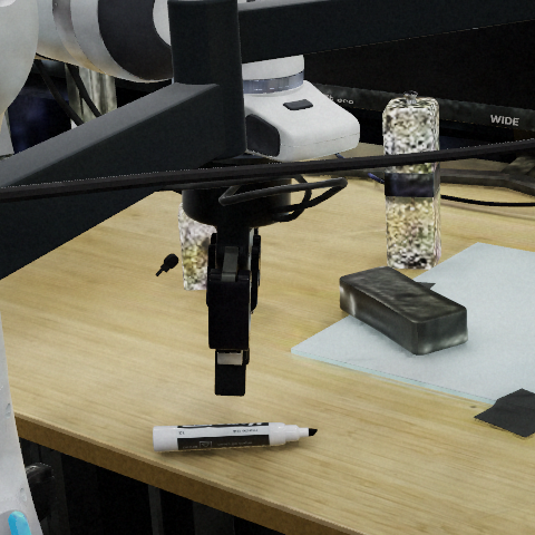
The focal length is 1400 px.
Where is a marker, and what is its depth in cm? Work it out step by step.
Location: (180, 437)
Edge pixels: (152, 439), (315, 432)
Apparent size = √((315 − 152)² + (439 − 432)²) = 163 px
True size ≈ 11.4 cm
Depth = focal length × true size / apparent size = 1400 × 11.4 / 163 = 97.9 cm
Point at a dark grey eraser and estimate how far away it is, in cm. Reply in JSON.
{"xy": [415, 313], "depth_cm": 111.5}
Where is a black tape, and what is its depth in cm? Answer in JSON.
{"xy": [521, 412], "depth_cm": 100.6}
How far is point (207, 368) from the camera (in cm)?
112.0
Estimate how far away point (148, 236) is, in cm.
144.2
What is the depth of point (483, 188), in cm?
152.9
